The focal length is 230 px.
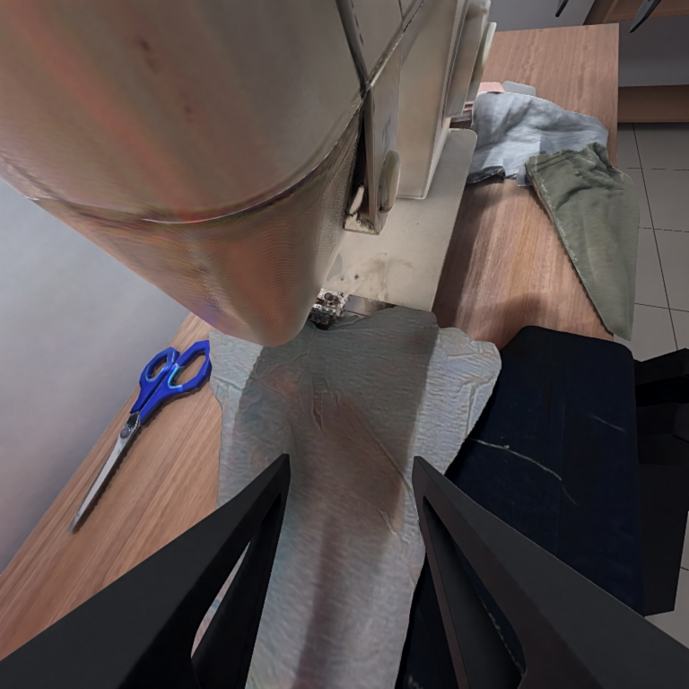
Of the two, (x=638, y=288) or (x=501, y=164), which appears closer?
(x=501, y=164)

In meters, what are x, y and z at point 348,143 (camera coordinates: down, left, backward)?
(-0.058, -0.001, -0.067)

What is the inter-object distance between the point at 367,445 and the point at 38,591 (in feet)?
1.092

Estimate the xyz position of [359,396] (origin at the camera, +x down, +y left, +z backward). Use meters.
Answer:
(0.038, -0.011, -0.168)

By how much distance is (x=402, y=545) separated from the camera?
141mm

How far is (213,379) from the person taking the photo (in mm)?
196

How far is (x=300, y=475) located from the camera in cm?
15.9

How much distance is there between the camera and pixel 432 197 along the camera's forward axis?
250mm

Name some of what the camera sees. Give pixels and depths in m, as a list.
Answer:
- blue handled scissors (153, 389): 0.262 m
- olive green garment (571, 190): 0.276 m

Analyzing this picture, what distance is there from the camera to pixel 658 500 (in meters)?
0.541

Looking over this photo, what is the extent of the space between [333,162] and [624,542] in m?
0.281

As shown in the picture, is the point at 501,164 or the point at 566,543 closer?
the point at 566,543

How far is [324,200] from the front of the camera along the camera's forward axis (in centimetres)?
6.7

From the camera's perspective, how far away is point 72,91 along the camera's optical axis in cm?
3.5

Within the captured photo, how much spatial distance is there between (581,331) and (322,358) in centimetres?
26.0

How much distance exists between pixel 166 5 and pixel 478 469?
0.247 m

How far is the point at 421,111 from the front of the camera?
18.8 centimetres

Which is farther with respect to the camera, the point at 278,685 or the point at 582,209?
the point at 582,209
